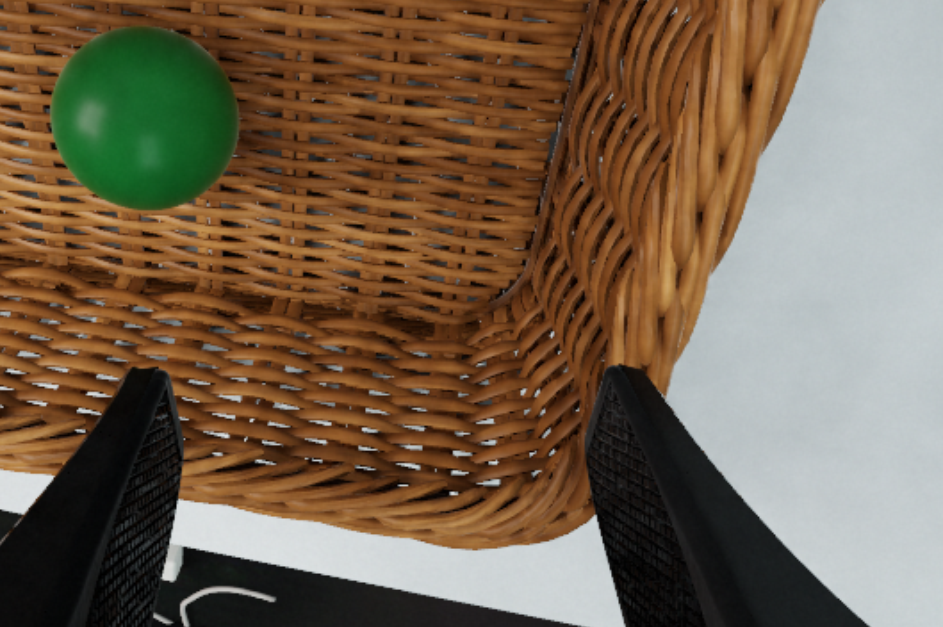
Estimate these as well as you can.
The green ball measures 41 mm across.
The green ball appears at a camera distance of 173 mm.
